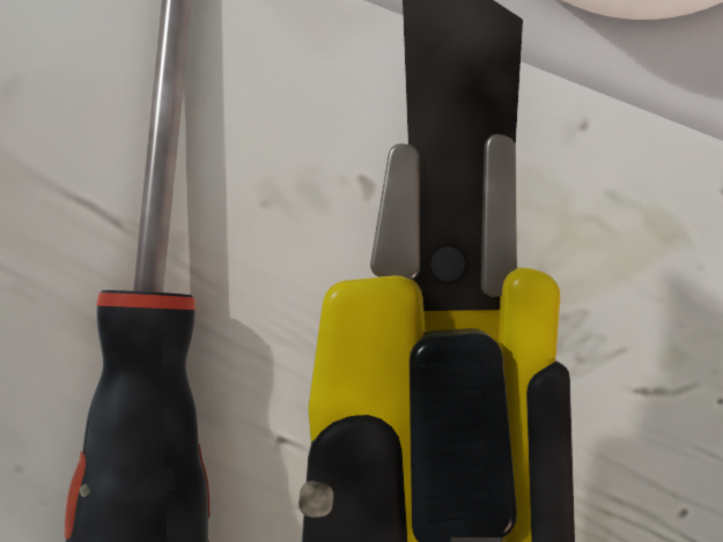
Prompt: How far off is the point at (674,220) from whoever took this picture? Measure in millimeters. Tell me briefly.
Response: The camera is separated from the point at (674,220) by 139 mm.

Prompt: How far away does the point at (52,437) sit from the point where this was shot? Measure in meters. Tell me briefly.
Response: From where the picture was taken, the point at (52,437) is about 0.149 m away.

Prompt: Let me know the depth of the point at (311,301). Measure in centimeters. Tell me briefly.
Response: The camera sees the point at (311,301) at a depth of 14.5 cm.

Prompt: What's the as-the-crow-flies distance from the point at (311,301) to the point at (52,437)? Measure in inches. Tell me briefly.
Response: The real-world distance between the point at (311,301) and the point at (52,437) is approximately 2.7 in.

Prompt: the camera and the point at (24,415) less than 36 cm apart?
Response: Yes.

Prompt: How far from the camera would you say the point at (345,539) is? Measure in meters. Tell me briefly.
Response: From where the picture was taken, the point at (345,539) is about 0.086 m away.

